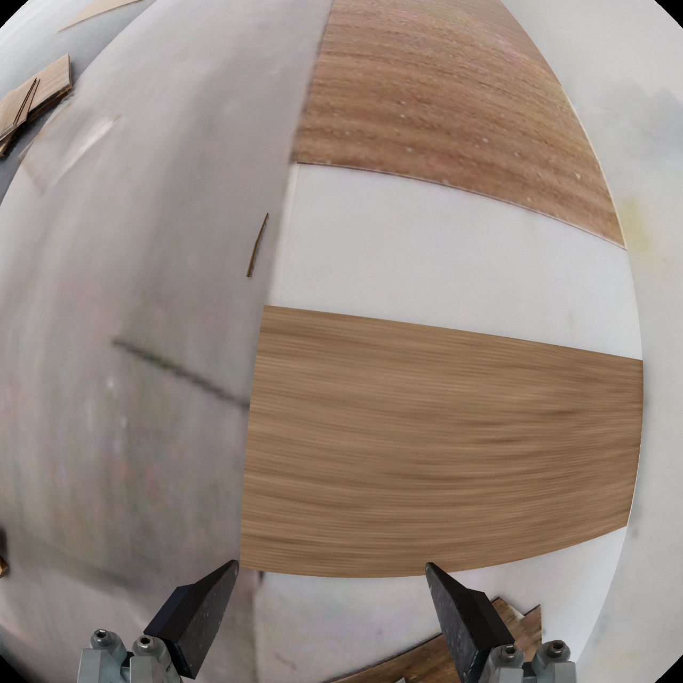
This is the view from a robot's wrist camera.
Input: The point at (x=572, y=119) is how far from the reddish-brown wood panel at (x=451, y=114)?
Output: 206 mm
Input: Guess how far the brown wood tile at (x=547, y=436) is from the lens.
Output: 178 mm
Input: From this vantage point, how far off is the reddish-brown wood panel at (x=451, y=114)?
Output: 219 mm
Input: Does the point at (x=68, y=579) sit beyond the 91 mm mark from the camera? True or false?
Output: True
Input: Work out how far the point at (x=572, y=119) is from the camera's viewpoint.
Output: 252 mm
